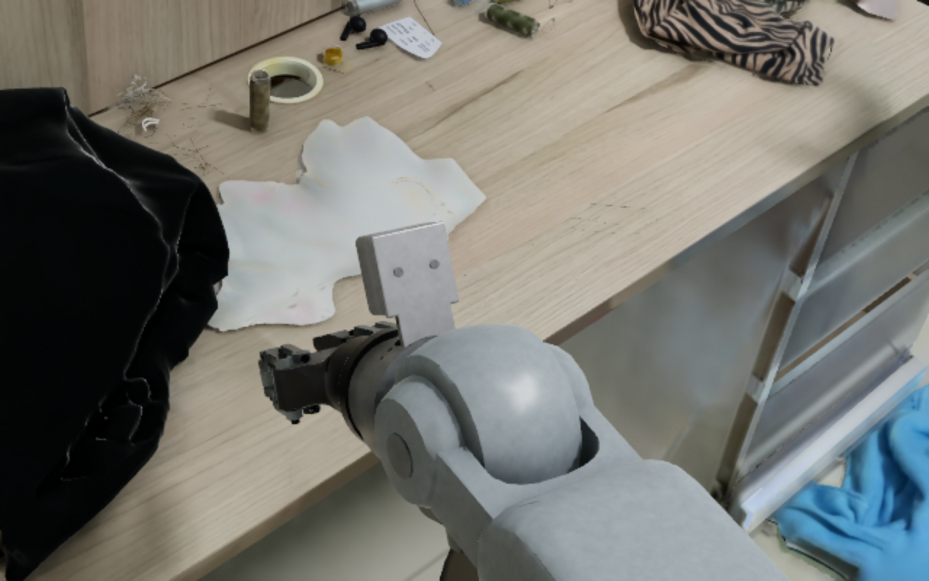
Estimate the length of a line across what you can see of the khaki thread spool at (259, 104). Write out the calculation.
Actual span: about 6.1 cm
Endpoints: (259, 69), (259, 133)
Apparent span = 133 - 69 = 64 px
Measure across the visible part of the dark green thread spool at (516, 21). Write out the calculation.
Actual span: about 5.7 cm
Endpoints: (486, 9), (538, 30)
Apparent span = sqrt((538 - 486)^2 + (30 - 9)^2) = 56 px
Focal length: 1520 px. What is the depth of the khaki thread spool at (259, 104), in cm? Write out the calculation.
Depth = focal length * actual span / apparent span = 1520 * 6.1 / 64 = 144.9 cm
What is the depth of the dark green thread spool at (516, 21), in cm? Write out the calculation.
Depth = focal length * actual span / apparent span = 1520 * 5.7 / 56 = 154.7 cm
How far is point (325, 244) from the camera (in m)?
1.301
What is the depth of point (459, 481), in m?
0.675
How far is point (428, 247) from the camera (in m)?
0.773
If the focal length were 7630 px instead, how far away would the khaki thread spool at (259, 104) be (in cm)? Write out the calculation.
Depth = focal length * actual span / apparent span = 7630 * 6.1 / 64 = 727.2 cm
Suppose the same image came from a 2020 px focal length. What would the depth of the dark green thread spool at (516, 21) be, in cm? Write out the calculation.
Depth = focal length * actual span / apparent span = 2020 * 5.7 / 56 = 205.6 cm
